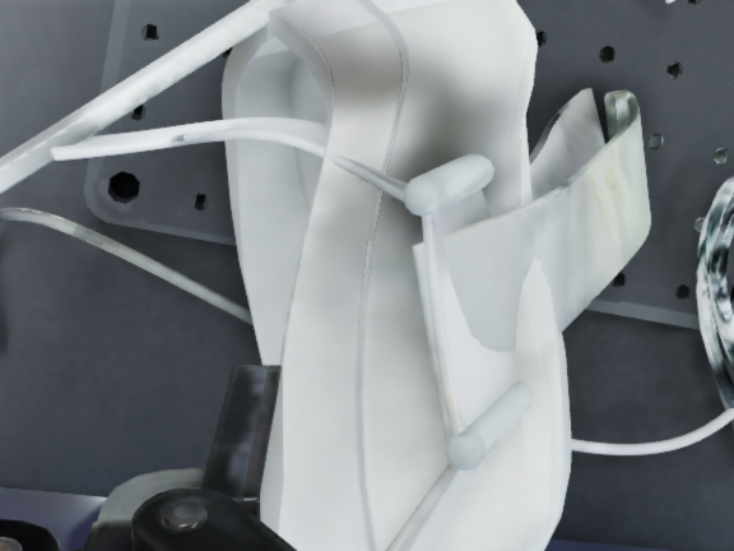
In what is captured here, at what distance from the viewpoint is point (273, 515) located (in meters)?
0.140

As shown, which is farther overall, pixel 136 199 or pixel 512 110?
pixel 136 199

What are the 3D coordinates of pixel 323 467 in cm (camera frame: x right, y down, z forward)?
(-1.2, 5.3, 29.0)

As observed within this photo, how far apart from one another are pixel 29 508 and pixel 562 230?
20.7cm

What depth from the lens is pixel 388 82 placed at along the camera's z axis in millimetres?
262

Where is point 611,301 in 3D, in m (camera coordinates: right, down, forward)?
(0.089, 0.009, 0.384)

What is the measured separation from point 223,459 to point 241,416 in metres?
0.011

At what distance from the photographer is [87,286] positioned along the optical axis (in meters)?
0.368

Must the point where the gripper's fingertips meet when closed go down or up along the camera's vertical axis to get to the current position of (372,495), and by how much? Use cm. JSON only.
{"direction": "down", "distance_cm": 4.2}

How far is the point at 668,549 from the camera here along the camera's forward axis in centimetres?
42.5

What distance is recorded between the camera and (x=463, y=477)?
0.890 feet

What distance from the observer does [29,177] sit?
0.357 meters

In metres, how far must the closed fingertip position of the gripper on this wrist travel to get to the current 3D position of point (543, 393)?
0.111

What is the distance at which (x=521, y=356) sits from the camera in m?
0.279

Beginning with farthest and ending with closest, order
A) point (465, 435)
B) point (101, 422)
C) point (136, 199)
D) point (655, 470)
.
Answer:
point (655, 470) → point (101, 422) → point (136, 199) → point (465, 435)

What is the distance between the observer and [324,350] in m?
0.283

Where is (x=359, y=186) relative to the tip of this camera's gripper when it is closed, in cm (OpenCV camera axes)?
(-3.1, -4.1, 9.9)

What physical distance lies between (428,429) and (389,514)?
0.085 feet

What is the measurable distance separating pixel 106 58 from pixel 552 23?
0.149 meters

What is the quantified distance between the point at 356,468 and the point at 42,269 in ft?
0.470

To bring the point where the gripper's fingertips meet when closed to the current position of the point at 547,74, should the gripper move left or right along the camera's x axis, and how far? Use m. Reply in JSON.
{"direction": "right", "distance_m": 0.033}

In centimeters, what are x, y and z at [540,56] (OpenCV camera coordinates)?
(5.9, -7.5, 36.1)

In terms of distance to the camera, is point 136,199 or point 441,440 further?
point 136,199

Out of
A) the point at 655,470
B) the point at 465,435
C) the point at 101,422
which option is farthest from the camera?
the point at 655,470

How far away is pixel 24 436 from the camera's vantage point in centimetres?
37.6

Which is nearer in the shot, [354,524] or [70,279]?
[354,524]

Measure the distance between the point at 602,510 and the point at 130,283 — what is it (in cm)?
20.3
